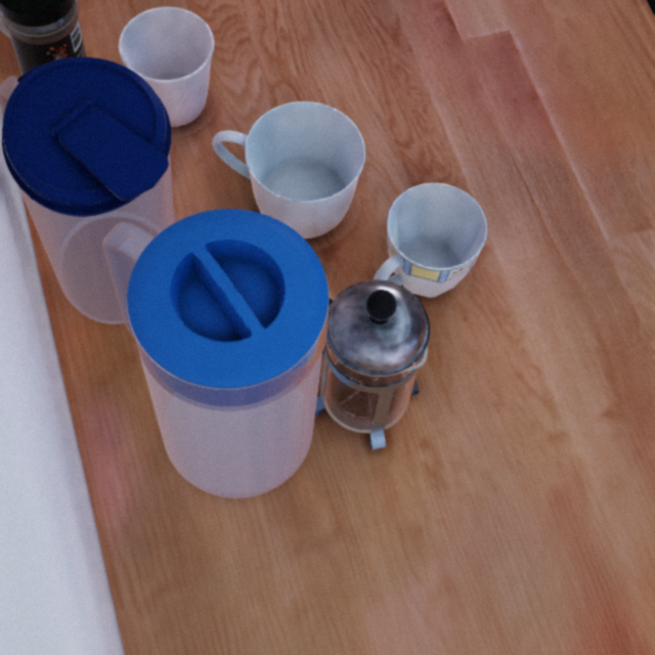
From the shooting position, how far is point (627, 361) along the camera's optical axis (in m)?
1.03

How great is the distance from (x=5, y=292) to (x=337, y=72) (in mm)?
559

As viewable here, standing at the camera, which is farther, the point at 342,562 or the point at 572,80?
the point at 572,80

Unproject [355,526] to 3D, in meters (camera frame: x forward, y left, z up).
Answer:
(0.961, -0.023, -0.159)

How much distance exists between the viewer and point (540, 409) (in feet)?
3.32

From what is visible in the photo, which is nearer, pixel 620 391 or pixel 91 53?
pixel 620 391

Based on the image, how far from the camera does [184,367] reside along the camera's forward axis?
75.1 centimetres

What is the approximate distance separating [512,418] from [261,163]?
316 mm

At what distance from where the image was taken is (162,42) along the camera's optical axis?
110.4 centimetres

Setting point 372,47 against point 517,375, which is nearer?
point 517,375

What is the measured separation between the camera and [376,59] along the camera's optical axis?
116.6 cm

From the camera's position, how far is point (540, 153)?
1.13m

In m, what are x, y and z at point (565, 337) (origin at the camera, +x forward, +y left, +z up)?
(1.043, -0.207, -0.008)

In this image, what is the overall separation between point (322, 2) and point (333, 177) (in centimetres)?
21.0

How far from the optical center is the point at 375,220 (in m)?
1.09

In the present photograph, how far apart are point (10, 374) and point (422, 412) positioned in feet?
1.55

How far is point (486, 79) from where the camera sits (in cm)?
116.1
